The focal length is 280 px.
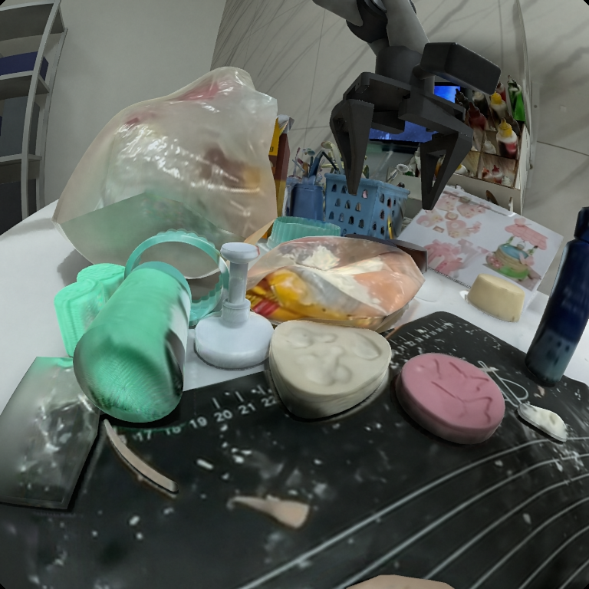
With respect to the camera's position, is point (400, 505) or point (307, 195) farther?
point (307, 195)

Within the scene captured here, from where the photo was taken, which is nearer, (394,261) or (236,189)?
(236,189)

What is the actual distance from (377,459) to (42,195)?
1.969 metres

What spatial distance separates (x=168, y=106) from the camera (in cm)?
14.5

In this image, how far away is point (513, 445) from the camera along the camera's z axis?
3.28 inches

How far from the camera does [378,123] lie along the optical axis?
22.4 centimetres

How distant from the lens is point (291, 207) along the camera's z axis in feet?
1.471

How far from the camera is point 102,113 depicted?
1.198 m

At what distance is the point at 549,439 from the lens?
0.272 feet

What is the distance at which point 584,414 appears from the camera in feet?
0.310

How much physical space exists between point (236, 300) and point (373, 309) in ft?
0.228

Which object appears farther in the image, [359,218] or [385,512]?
[359,218]

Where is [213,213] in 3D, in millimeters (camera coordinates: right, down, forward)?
(-43, -43, 144)

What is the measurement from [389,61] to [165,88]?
6.099 feet

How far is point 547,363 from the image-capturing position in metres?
0.120

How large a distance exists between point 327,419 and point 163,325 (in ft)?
0.217

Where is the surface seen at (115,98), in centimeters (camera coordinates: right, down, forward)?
(-109.6, -119.9, 120.2)
